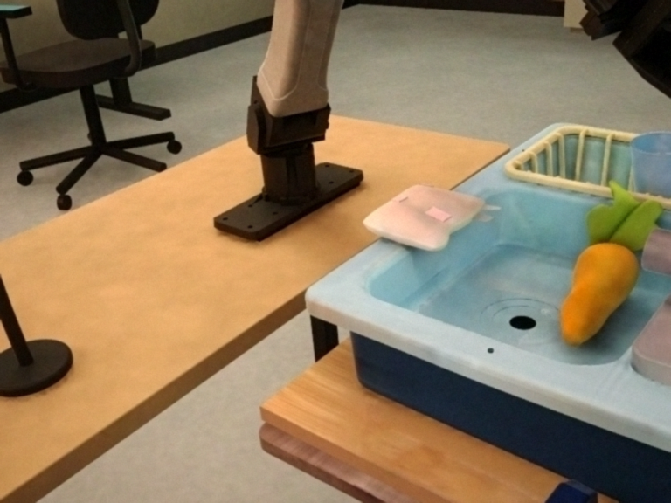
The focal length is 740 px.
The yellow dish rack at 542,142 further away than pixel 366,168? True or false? false
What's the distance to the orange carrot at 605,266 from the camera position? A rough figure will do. 52 centimeters
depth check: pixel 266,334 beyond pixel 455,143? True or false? false
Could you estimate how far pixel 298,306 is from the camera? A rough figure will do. 71 centimeters
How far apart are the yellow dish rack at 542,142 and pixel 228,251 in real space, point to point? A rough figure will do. 34 centimeters
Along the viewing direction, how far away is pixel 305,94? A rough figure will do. 75 centimeters
